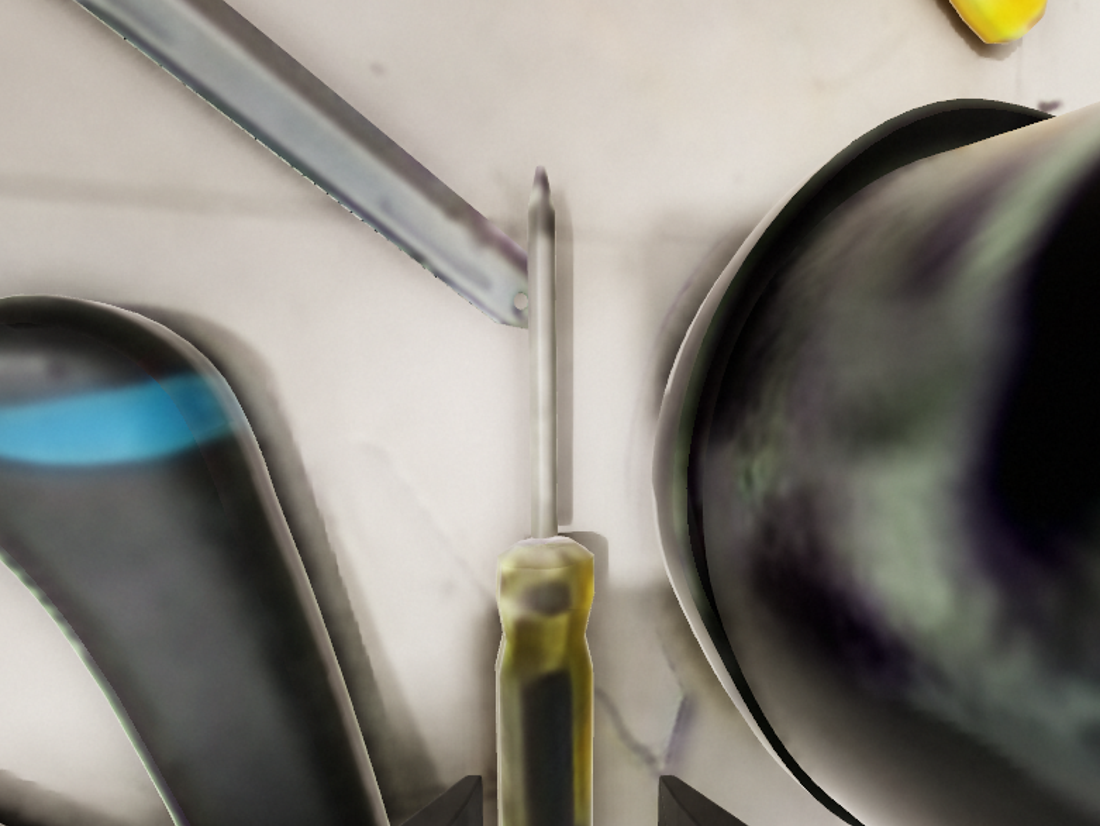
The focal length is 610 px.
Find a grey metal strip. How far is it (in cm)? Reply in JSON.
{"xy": [266, 110], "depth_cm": 10.7}
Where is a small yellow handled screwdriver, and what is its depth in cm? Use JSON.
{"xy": [531, 777], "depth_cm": 11.7}
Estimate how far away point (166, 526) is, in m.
0.095
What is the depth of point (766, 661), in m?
0.105
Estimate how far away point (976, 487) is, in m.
0.070
